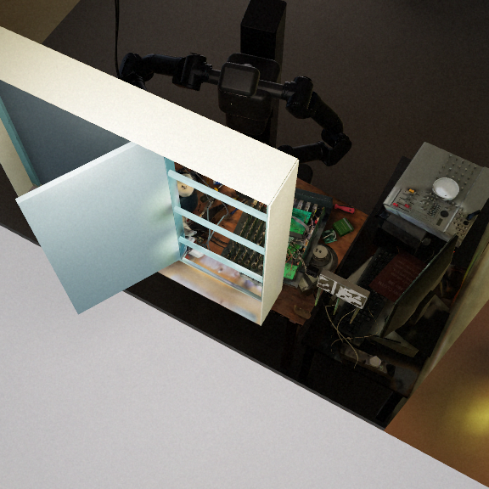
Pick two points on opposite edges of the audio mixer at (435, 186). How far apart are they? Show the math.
True size ≈ 38.9 cm
Edge pixels: (405, 170), (481, 211)
Size in the image = √((481 − 405)² + (211 − 170)²) = 86 px
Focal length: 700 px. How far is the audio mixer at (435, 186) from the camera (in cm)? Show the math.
Depth = focal length × true size / size in the image = 700 × 38.9 / 86 = 316.6 cm
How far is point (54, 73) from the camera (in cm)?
215.9
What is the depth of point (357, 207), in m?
4.107
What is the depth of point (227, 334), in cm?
377.4
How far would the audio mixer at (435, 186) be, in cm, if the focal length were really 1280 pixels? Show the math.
Depth = focal length × true size / size in the image = 1280 × 38.9 / 86 = 579.0 cm
